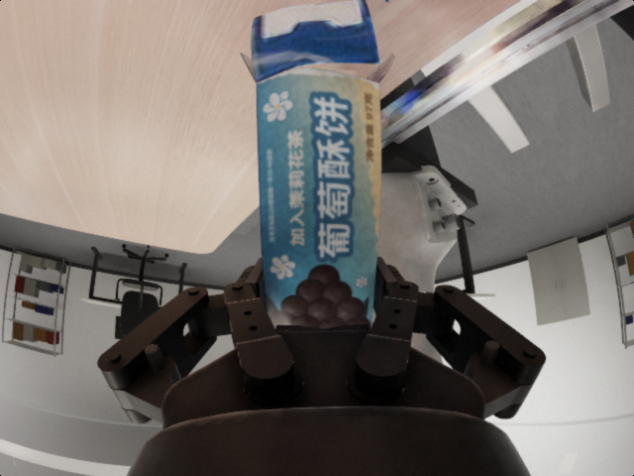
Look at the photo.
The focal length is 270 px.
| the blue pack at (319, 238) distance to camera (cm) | 11.9 |
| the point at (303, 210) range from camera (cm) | 11.5 |
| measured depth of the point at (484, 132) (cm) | 116.7 |
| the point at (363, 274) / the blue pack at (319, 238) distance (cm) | 2.7 |
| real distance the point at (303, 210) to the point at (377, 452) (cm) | 10.1 |
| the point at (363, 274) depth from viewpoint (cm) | 12.6 |
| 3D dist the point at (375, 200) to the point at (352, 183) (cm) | 1.3 |
